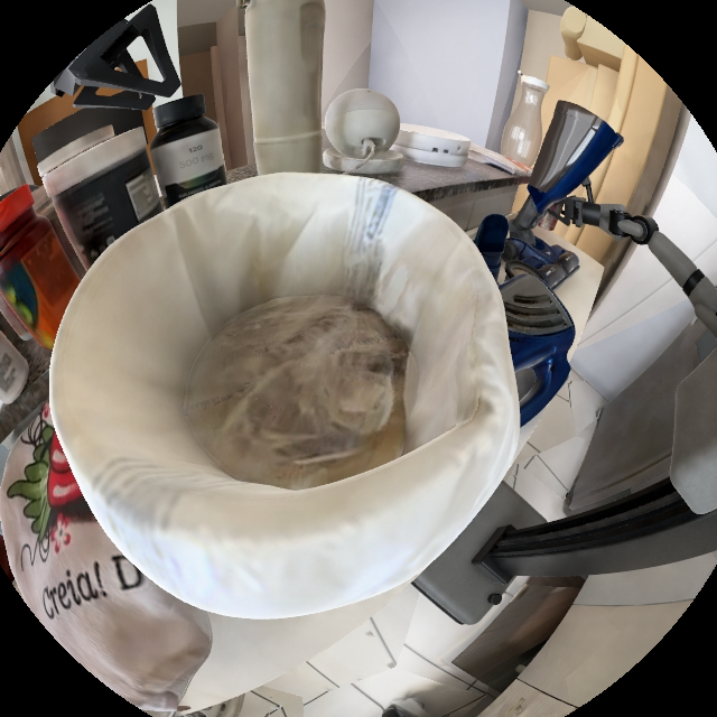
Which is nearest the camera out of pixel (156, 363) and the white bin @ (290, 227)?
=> pixel (156, 363)
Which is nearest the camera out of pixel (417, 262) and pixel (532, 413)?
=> pixel (417, 262)
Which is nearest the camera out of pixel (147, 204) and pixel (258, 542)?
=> pixel (258, 542)
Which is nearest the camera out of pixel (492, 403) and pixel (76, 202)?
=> pixel (492, 403)
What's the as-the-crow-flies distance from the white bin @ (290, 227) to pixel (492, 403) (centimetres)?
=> 16.3cm
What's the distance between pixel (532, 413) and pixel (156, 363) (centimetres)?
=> 31.3cm
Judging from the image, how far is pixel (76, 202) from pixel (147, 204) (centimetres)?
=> 6.0cm
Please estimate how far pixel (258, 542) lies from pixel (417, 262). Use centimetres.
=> 13.7cm
